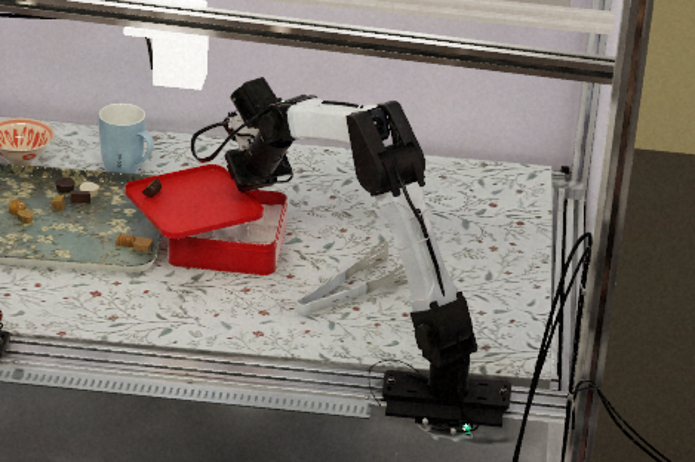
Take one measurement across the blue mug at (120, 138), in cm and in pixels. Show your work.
Physical size ≈ 9.4 cm
Opposite edges: (99, 140), (150, 136)
Size in the image = √((150 - 99)² + (140 - 136)²) = 51 px
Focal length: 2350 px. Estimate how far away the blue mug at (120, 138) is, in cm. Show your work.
Depth = focal length × physical size / size in the image = 2350 × 9.4 / 51 = 433.1 cm
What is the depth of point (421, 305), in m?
3.62
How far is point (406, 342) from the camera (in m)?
3.82
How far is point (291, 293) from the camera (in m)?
3.92
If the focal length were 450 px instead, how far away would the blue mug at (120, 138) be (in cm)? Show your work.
Depth = focal length × physical size / size in the image = 450 × 9.4 / 51 = 82.9 cm
